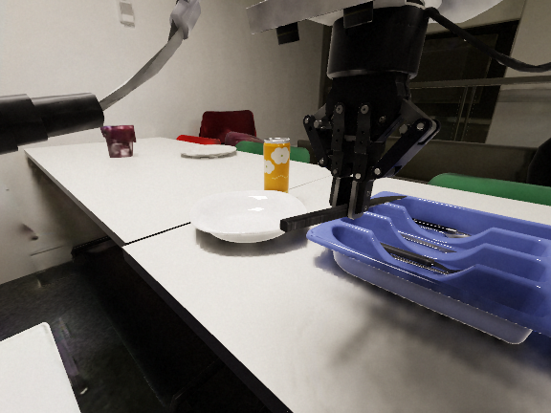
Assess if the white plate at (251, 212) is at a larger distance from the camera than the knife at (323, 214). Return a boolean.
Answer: True
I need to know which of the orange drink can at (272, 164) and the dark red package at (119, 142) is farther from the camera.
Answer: dark red package
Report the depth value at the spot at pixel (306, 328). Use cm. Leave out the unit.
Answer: 28.9
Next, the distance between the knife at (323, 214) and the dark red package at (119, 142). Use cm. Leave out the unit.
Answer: 117.4
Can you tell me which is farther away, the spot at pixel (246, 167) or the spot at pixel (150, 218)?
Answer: spot at pixel (246, 167)
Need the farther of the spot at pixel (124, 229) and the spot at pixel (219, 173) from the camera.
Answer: spot at pixel (219, 173)
